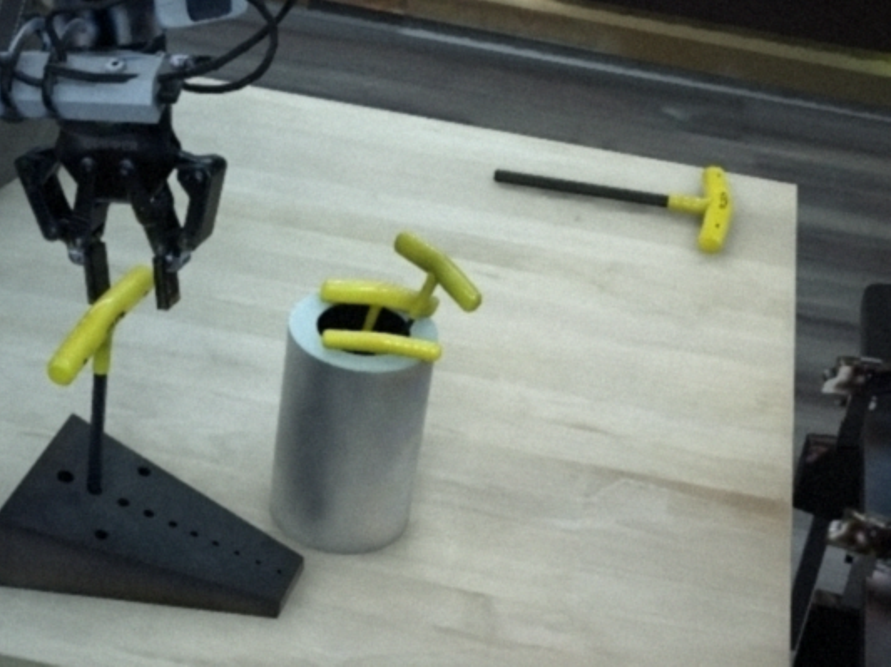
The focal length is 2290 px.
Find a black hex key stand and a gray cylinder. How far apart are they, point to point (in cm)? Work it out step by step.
Black hex key stand: at (56, 520), depth ≈ 151.4 cm
Gray cylinder: at (330, 480), depth ≈ 154.8 cm
Offset in the image plane ≈ 18.3 cm
Depth offset = 154.8 - 151.4 = 3.4 cm
Distance = √(offset in the image plane² + depth offset²) = √(18.3² + 3.4²) = 18.6 cm
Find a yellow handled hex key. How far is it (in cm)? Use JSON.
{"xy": [116, 305], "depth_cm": 146.7}
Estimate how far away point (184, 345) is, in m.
1.77
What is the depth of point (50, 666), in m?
1.46
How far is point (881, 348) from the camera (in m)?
1.82
